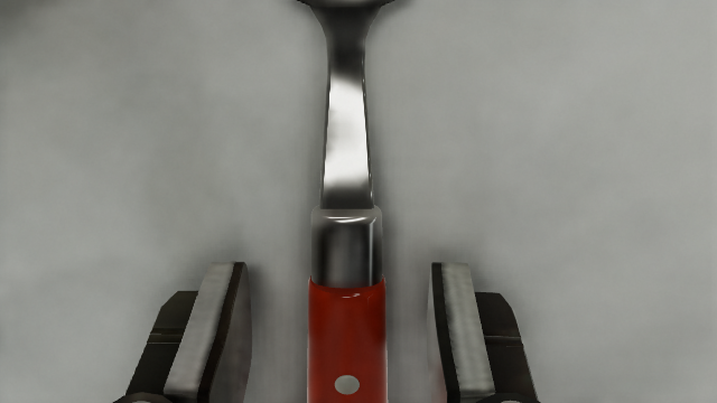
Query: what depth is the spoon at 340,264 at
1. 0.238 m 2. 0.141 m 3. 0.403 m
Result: 2.
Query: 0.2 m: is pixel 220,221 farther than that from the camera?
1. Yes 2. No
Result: 2.
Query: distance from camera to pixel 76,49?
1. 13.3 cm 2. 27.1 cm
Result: 1.
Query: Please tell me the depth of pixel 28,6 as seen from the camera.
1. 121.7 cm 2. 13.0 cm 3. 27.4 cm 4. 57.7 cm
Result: 2.
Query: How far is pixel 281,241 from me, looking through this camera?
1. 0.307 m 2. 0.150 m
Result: 2.
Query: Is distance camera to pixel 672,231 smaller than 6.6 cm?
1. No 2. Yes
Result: 1.
